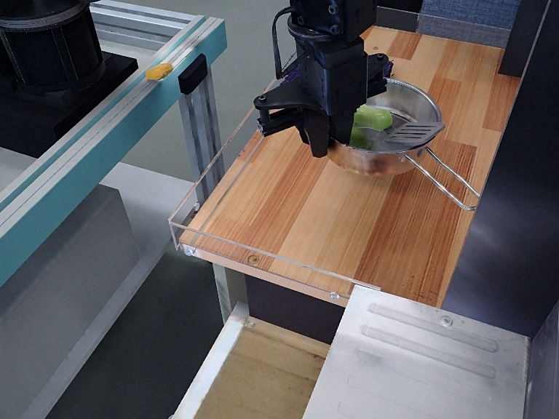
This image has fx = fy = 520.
The surface at <55, 246> sits 64 cm from the camera.
Along the camera's viewing axis, the light green toy at <373, 121> is 40 cm out.
Looking through the camera, the surface at <57, 46> is about 49 cm away.
